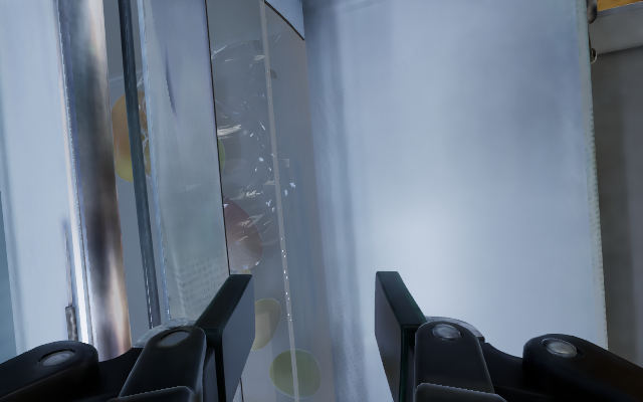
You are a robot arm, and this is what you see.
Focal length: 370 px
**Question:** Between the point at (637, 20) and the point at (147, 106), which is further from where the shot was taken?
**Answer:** The point at (637, 20).

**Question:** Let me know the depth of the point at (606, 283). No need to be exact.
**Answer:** About 41 cm.

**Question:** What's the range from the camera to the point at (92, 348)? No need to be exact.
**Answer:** About 7 cm.

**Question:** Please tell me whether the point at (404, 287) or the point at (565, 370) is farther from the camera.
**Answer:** The point at (404, 287).

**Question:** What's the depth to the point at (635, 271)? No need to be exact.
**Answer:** About 40 cm.

